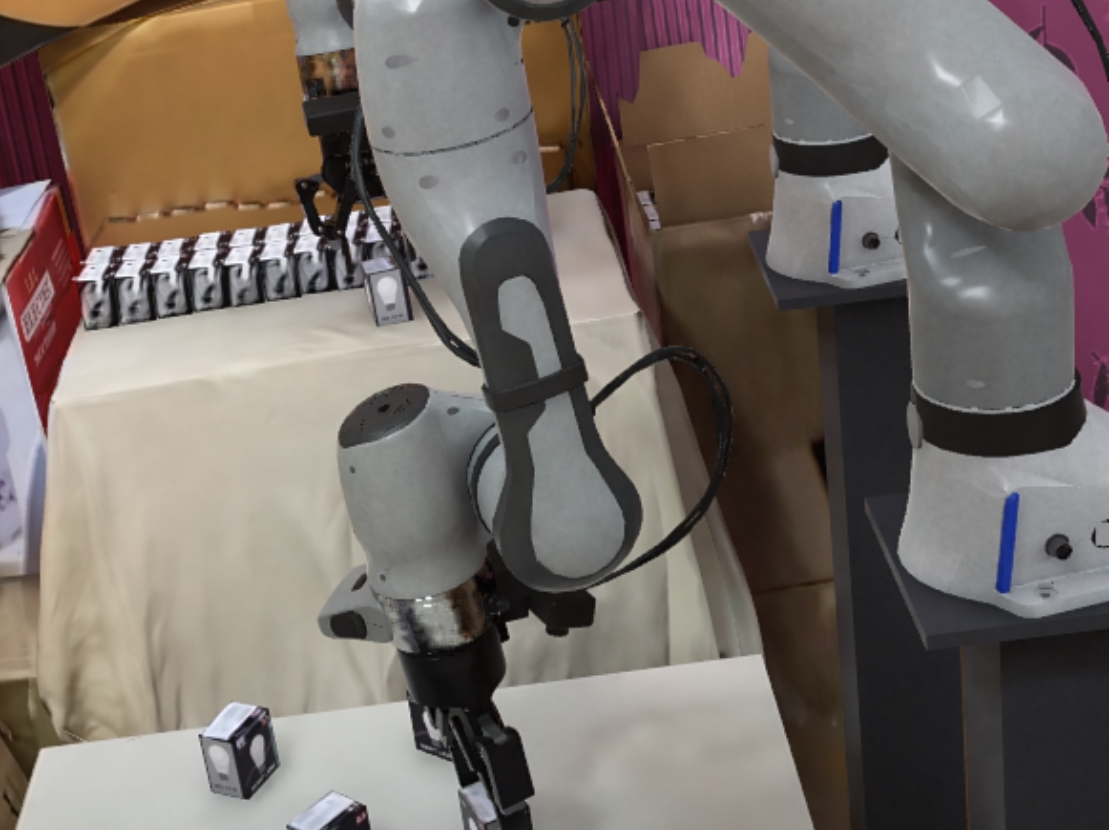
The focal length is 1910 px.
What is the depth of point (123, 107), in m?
2.149
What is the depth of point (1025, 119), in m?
1.140
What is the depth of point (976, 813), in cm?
150.8
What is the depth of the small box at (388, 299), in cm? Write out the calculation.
Physical size ≈ 7.0 cm
Opposite edges: (380, 257), (393, 324)
Apparent size = √((393 - 380)² + (324 - 257)²) = 68 px
Depth = focal length · physical size / apparent size = 1910 · 7.0 / 68 = 196.6 cm
